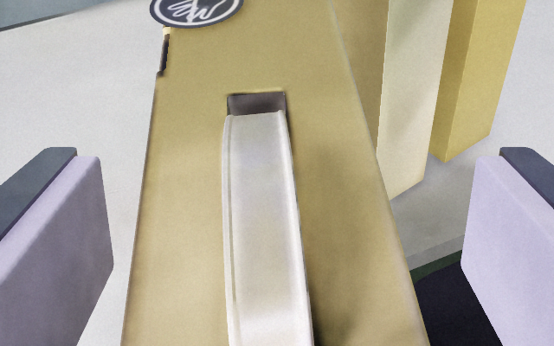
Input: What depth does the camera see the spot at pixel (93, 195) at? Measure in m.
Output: Roughly 0.07 m.
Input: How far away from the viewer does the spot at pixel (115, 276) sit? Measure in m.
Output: Roughly 0.52 m.
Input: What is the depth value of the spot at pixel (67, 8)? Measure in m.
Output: Roughly 1.22 m.
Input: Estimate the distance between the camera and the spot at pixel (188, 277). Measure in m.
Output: Roughly 0.14 m.
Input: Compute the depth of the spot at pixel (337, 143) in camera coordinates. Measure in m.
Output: Roughly 0.17 m.
